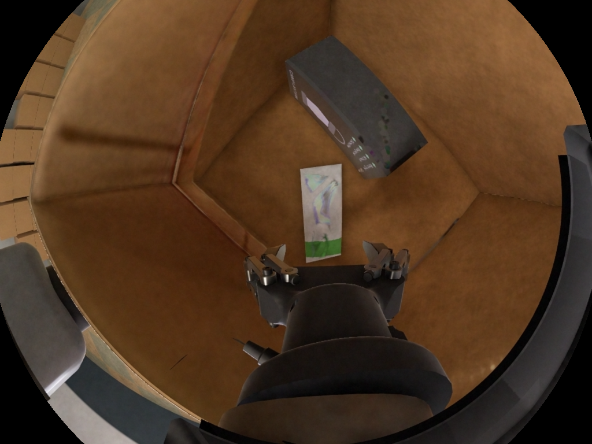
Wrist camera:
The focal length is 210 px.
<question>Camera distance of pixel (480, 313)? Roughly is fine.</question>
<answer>16 centimeters.</answer>
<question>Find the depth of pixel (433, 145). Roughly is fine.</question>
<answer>29 centimeters.</answer>
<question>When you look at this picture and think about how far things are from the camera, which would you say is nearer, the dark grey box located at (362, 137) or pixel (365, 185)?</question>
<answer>The dark grey box located at (362, 137).</answer>
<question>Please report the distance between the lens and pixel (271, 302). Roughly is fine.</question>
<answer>11 centimeters.</answer>
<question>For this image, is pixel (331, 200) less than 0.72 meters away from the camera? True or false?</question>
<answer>True.</answer>
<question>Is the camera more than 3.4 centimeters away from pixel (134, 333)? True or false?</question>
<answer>True.</answer>
